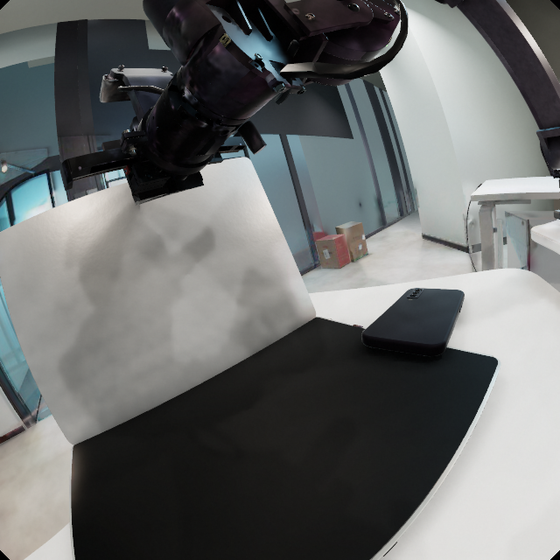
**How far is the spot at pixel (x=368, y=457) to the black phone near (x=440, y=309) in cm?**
Approx. 18.3 centimeters.

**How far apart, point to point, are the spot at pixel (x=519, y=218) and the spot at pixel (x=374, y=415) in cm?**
Approx. 143.2 centimeters.

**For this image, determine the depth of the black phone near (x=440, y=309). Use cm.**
Approx. 24.7 centimeters.

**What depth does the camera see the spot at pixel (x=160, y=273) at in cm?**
Approx. 25.1 centimeters.

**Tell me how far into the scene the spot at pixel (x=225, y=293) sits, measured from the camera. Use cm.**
Approx. 28.2 centimeters.

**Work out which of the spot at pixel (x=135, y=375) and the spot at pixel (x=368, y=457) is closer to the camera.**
The spot at pixel (x=368, y=457).

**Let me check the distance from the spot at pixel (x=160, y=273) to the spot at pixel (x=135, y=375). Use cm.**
Approx. 10.5 centimeters.

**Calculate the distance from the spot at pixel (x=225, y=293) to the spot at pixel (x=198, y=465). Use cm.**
Approx. 17.5 centimeters.

